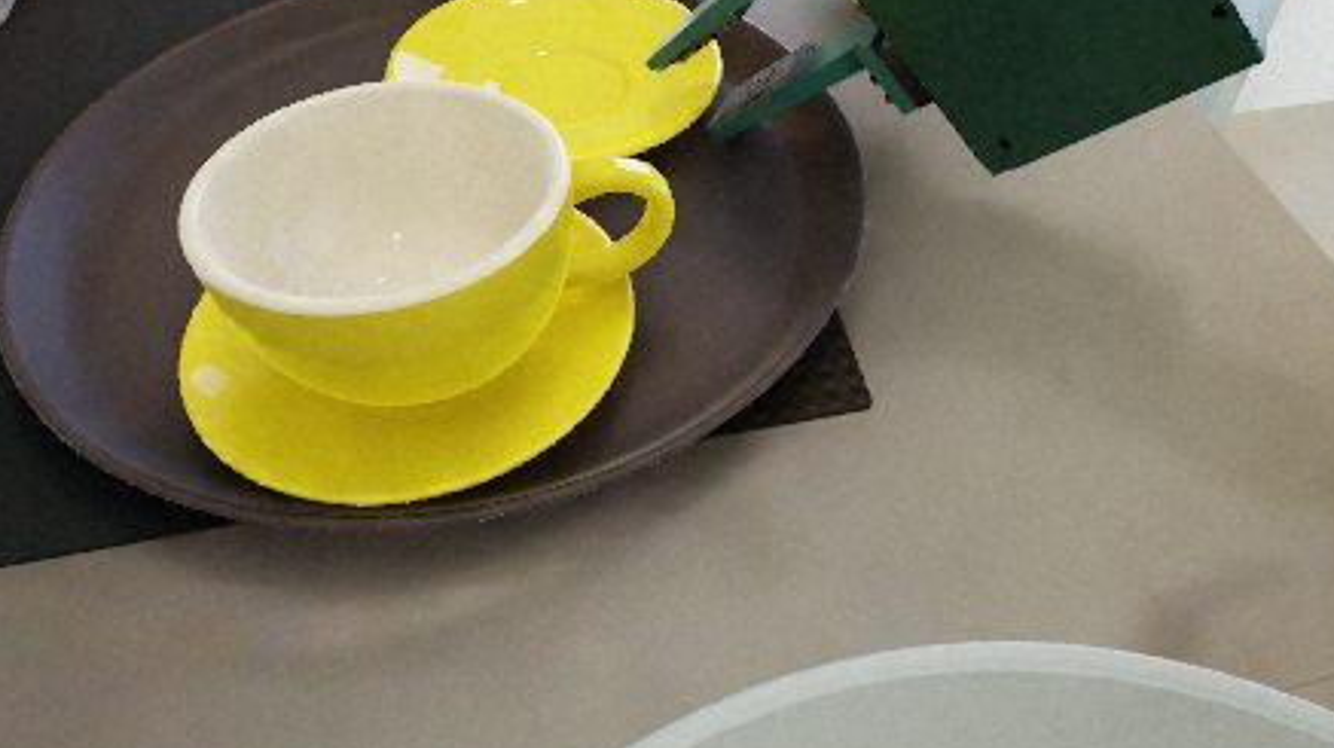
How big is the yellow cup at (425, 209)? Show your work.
Real size ~ 9.4 cm
Opposite edges: (248, 344), (545, 119)
Size in pixels = sqrt((545 - 248)**2 + (344 - 119)**2) = 373 px
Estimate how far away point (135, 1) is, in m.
0.432
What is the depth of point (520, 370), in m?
0.286
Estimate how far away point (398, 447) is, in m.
0.264
